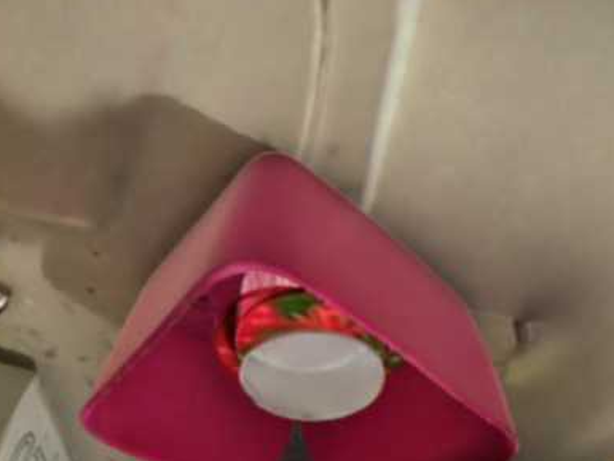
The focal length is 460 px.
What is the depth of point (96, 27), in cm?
10.8
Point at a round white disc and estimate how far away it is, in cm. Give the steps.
Position in the image: (287, 375)
Edge pixels: (239, 374), (383, 374)
Size in pixels = 383 - 239 = 144 px
Actual size ~ 5.2 cm
Depth = focal length * actual size / size in pixels = 460 * 5.2 / 144 = 16.6 cm
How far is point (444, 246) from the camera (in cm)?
16.4
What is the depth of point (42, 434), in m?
0.219
